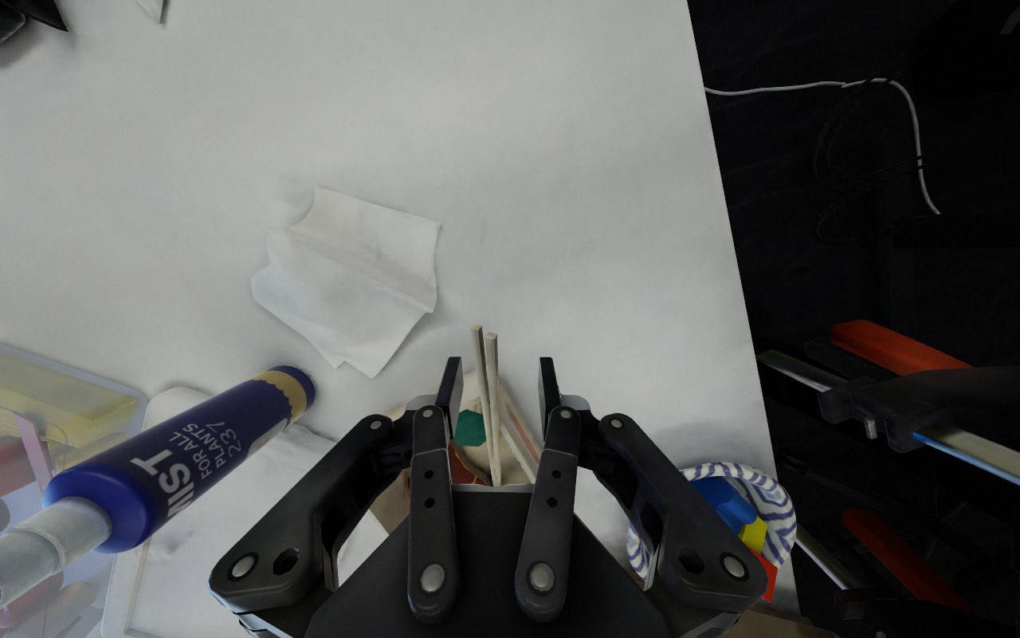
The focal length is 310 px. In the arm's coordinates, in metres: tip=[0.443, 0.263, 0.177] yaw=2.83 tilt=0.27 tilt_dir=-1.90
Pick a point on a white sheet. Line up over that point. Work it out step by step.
White sheet: at (316, 284)
Where the gripper would land: (503, 324)
Offset right in the picture ≈ -0.124 m
Offset up in the picture ≈ 0.042 m
Picture right, in the arm's axes = (cos(yaw), sin(yaw)) = (cos(2.83), sin(2.83)) = (-0.952, 0.307)
Picture up, in the arm's axes = (-sin(yaw), cos(yaw)) = (-0.307, -0.952)
Move = offset right · picture right + offset up · picture up = -0.124 · (-0.952, 0.307) + 0.042 · (-0.307, -0.952) = (0.105, -0.078) m
Goal = tip + move = (0.443, 0.263) + (0.105, -0.078) = (0.548, 0.185) m
Length of the move = √(0.105² + (-0.078)²) = 0.131 m
Lined up before the move (within 0.02 m)? 0.131 ≥ 0.02, so no
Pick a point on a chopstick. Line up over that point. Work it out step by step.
Chopstick: at (483, 385)
Where the gripper would land: (503, 324)
Offset right in the picture ≈ -0.011 m
Offset up in the picture ≈ -0.019 m
Picture right, in the arm's axes = (cos(yaw), sin(yaw)) = (cos(2.83), sin(2.83)) = (-0.952, 0.307)
Picture up, in the arm's axes = (-sin(yaw), cos(yaw)) = (-0.307, -0.952)
Move = offset right · picture right + offset up · picture up = -0.011 · (-0.952, 0.307) + (-0.019) · (-0.307, -0.952) = (0.016, 0.015) m
Goal = tip + move = (0.443, 0.263) + (0.016, 0.015) = (0.459, 0.278) m
Length of the move = √(0.016² + 0.015²) = 0.022 m
Lined up before the move (within 0.02 m)? 0.022 ≥ 0.02, so no
